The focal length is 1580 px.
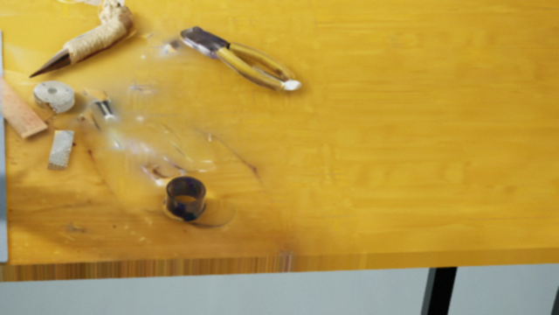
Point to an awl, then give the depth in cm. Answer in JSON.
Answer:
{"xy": [99, 41], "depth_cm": 136.0}

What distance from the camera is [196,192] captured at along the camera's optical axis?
48.73 inches

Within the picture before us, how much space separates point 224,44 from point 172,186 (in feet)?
0.626

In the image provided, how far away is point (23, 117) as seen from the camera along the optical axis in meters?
1.293

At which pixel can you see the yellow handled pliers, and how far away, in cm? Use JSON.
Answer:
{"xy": [203, 38], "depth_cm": 137.7}

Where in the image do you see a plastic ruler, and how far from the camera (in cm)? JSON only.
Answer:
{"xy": [10, 98], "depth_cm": 131.0}

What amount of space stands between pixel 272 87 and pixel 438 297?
811 mm

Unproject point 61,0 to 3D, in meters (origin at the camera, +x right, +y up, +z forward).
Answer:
(-0.196, 0.141, 1.420)

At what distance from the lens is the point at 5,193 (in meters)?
1.229

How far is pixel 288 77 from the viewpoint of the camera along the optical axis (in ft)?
4.435

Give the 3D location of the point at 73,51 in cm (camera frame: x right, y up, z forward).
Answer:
(-17.6, 9.1, 134.8)

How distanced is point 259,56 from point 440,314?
32.60 inches

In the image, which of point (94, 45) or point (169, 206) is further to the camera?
point (94, 45)

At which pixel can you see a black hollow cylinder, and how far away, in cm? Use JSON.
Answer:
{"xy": [183, 188], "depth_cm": 123.9}

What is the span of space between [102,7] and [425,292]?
0.856 meters

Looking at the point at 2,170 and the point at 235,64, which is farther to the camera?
the point at 235,64

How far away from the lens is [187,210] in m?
1.217

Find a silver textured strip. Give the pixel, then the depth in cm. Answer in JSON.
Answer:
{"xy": [59, 151], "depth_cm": 126.9}

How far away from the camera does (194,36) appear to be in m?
1.377

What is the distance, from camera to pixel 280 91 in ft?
4.400

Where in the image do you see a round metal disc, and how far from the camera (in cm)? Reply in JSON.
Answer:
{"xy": [58, 94], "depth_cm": 131.2}

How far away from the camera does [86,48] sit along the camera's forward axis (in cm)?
135.3
